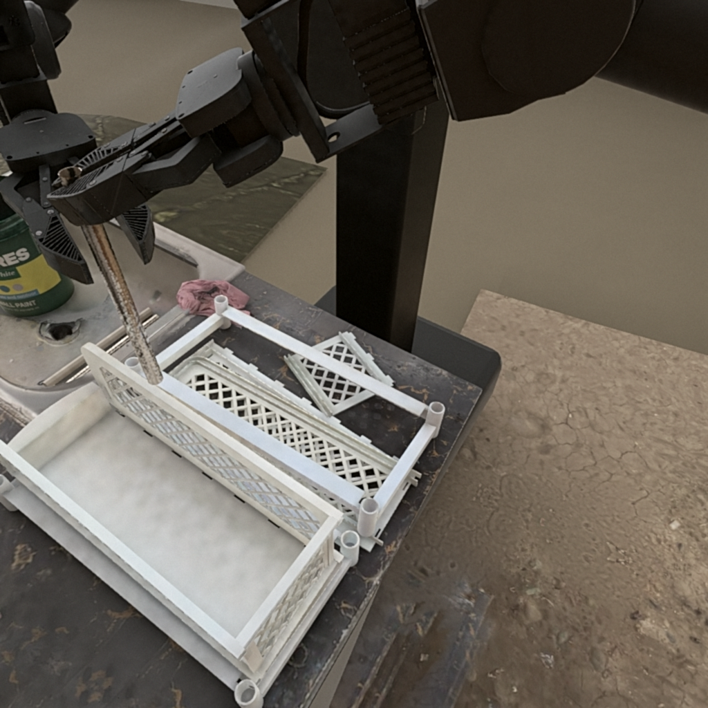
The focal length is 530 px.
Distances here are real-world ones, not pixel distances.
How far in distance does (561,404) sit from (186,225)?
163.7 centimetres

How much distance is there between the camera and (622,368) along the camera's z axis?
5.802 feet

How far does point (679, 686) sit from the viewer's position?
1.17 m

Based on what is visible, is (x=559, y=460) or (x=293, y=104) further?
(x=559, y=460)

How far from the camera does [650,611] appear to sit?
1.27 metres

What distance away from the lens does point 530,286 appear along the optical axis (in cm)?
204.8

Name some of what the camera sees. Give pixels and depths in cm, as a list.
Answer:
- white lattice panel (335, 437): 70.2 cm
- metallic pole (116, 276): 43.7 cm

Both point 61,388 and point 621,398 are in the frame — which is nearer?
point 61,388

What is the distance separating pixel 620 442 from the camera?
1.58 metres

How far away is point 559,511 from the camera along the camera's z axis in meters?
1.44

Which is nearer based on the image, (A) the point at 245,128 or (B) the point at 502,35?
(B) the point at 502,35

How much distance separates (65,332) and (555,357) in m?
1.46

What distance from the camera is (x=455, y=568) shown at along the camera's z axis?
1346 millimetres

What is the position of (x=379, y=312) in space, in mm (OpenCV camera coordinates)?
(55, -90, 1162)

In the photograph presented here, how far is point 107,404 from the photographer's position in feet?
2.26

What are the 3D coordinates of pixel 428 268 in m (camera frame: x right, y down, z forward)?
(0.295, -0.338, 2.108)

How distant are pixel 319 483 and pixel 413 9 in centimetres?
46.7

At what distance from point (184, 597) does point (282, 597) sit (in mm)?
80
